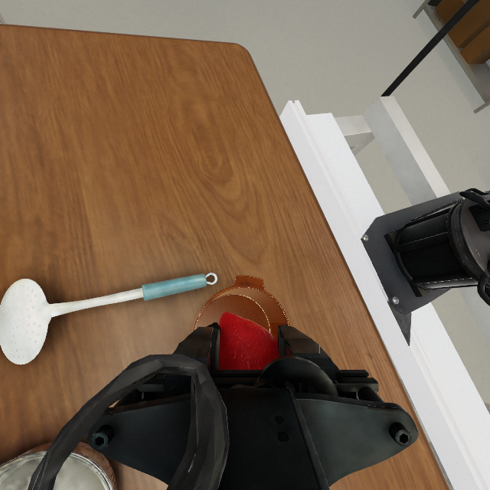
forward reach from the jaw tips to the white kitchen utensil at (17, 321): 0.023 metres.
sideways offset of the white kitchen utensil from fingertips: Left by 0.161 metres.
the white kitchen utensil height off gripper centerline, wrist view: Up by 0.007 metres.
